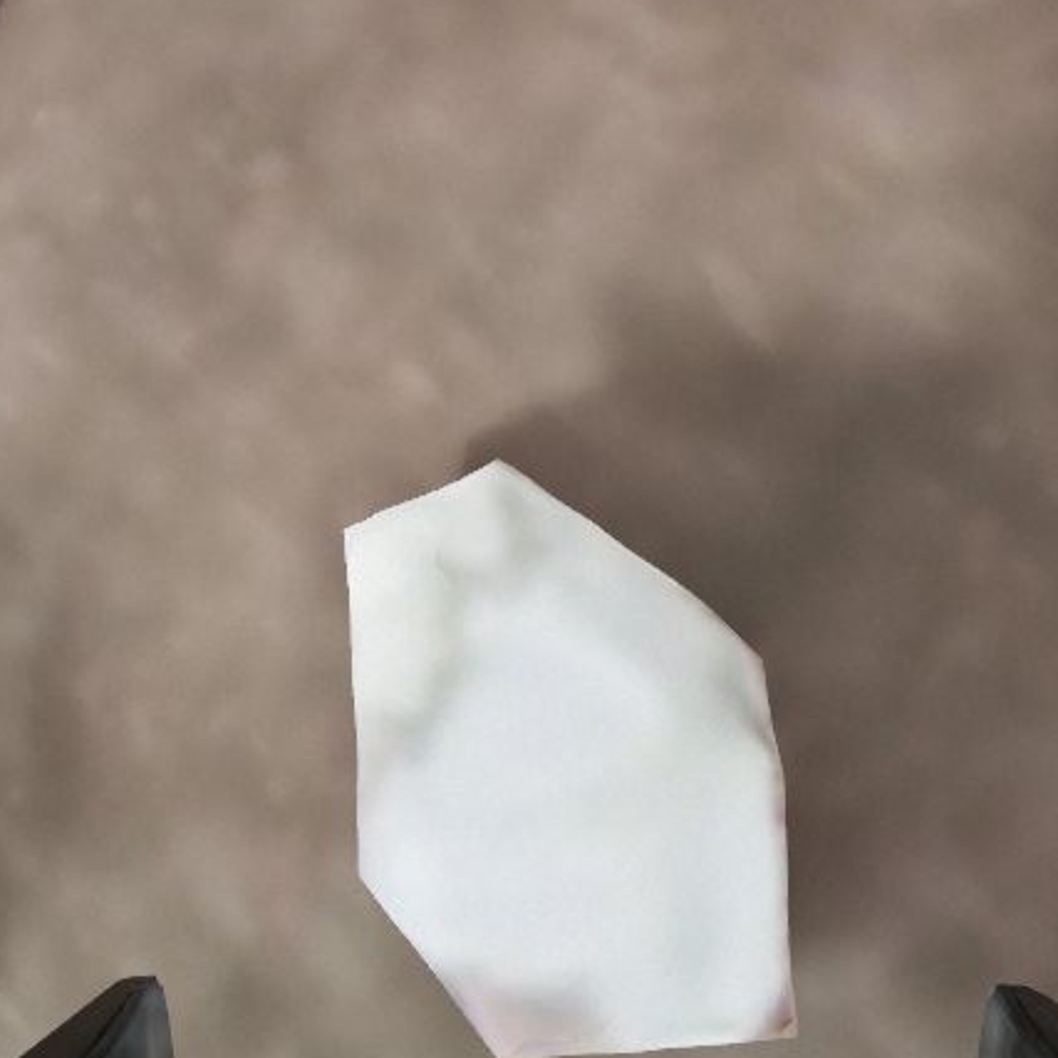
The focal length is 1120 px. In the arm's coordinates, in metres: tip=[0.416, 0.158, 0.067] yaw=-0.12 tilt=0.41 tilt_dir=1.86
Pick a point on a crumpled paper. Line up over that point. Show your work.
Crumpled paper: pixel (524, 804)
Where the gripper would land: (581, 998)
Error right in the picture ≈ -0.005 m
Error up in the picture ≈ 0.017 m
Picture right, in the arm's axes = (cos(yaw), sin(yaw)) = (cos(-0.12), sin(-0.12)) = (0.993, -0.120)
Picture up, in the arm's axes = (-sin(yaw), cos(yaw)) = (0.120, 0.993)
Move = error right × picture right + error up × picture up = -0.005 × (0.993, -0.120) + 0.017 × (0.120, 0.993) = (-0.003, 0.017) m
Target = tip + move = (0.416, 0.158) + (-0.003, 0.017) = (0.413, 0.175) m
Length of the move = √((-0.003)² + 0.017²) = 0.017 m
Lined up before the move (within 0.02 m)? 0.017 < 0.02, so yes
